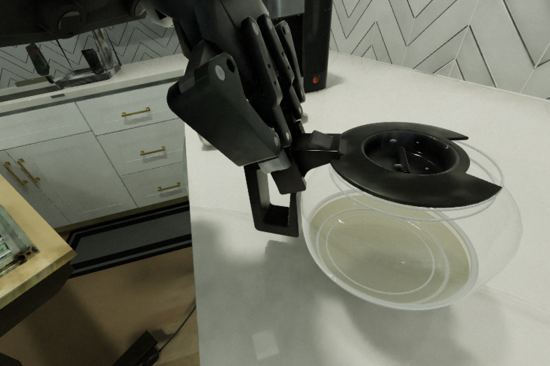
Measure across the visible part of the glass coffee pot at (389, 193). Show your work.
Physical size ≈ 12.4 cm
Edge pixels: (374, 122), (396, 309)
Size in the image = √((396 − 374)² + (309 − 122)²) = 188 px
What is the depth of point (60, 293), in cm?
132.0
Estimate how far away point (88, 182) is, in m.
1.435
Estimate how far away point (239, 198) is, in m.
0.320
